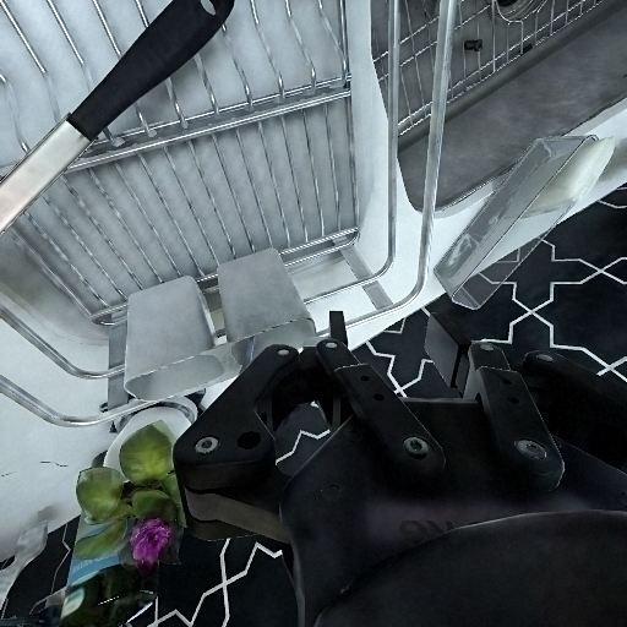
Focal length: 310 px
1. Estimate the distance between the camera and the plant at (x=126, y=481). In millimetres, please. Return JSON.
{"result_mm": 340}
2. how far between the spot at pixel (x=483, y=185) and the utensil holder at (x=252, y=282)
In millimetres, please. Return JSON.
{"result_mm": 357}
3. Please tell me whether the transparent sponge caddy at (x=468, y=260) or the utensil holder at (x=252, y=282) is farther from the camera. Return JSON.
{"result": "transparent sponge caddy"}
4. Would you say the sink grid at (x=476, y=45) is behind the metal dish rack at (x=380, y=303), depth-wise, from the camera's view? Return JSON.
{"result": true}
5. Depth reading at the black-handled utensil at (x=50, y=153) (millimetres)? Return JSON.
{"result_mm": 169}
6. Which would the camera see as farther away: the spot at pixel (x=483, y=185) or the spot at pixel (x=174, y=98)? Return JSON.
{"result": "spot at pixel (x=483, y=185)"}
7. Straight-line distance, the plant at (x=126, y=481) to the metal dish rack at (x=380, y=303) (millimetres)? Return JSON.
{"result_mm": 335}
